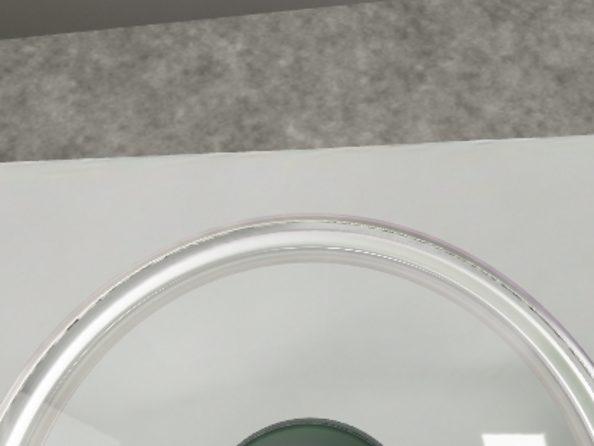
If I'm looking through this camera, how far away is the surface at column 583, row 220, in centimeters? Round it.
38 cm
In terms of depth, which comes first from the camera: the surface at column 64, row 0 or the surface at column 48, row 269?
the surface at column 48, row 269
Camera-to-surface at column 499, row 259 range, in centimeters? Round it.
37 cm
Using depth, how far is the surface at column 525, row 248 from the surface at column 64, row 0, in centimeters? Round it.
119 cm
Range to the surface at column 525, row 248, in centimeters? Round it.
37 cm
